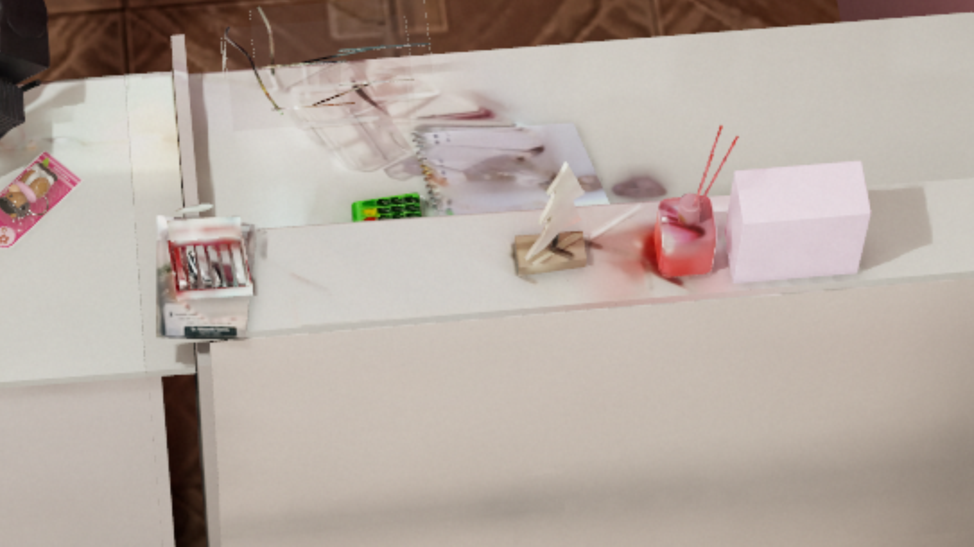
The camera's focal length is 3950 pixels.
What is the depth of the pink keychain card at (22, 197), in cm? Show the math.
True span ≈ 5.7 cm
Endpoints: (9, 183), (43, 219)
Apparent span = √((43 − 9)² + (219 − 183)²) = 50 px
Depth = focal length × true span / apparent span = 3950 × 5.7 / 50 = 450.3 cm
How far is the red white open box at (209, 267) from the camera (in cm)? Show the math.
True span ≈ 8.7 cm
Endpoints: (206, 218), (212, 297)
Apparent span = √((212 − 206)² + (297 − 218)²) = 79 px
Depth = focal length × true span / apparent span = 3950 × 8.7 / 79 = 435.0 cm
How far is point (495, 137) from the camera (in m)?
4.584
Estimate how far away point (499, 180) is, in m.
4.553
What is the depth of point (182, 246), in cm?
437.5
